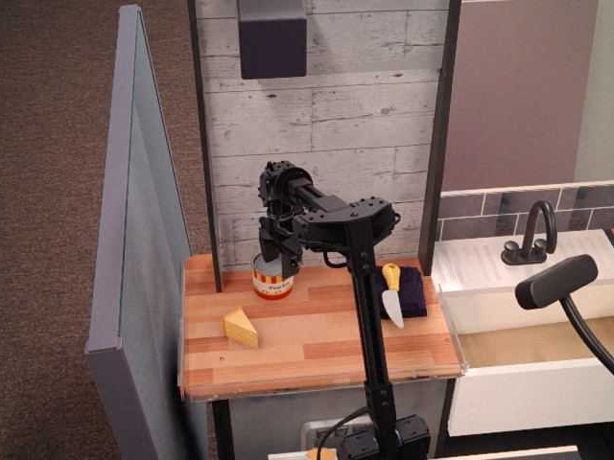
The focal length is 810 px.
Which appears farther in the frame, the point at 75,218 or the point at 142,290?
the point at 75,218

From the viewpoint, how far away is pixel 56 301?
78.33 inches

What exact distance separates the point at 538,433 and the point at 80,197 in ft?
4.72

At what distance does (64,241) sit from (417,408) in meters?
1.27

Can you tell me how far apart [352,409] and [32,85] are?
6.655 feet

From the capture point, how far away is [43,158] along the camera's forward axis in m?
2.45

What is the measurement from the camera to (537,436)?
145.1 centimetres

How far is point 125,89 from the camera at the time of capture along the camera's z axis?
1257 mm

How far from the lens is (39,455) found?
165.3cm

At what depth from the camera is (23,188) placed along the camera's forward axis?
7.672 feet

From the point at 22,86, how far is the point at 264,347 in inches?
77.02

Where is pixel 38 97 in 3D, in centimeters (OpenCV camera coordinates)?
(-90.4, -44.8, 272.3)

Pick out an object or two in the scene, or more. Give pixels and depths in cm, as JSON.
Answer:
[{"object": "dark towel", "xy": [408, 291], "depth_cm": 124.7}, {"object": "knife", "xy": [393, 273], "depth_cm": 125.6}, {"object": "yellow cheese wedge", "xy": [235, 321], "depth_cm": 116.9}]

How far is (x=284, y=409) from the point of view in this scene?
1180mm

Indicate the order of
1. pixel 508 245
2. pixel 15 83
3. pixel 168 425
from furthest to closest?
pixel 15 83, pixel 508 245, pixel 168 425

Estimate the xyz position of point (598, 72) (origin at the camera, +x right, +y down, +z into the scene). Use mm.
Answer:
(685, -371, 1893)

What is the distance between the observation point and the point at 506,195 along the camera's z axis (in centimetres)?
131.0

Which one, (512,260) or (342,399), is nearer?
(342,399)
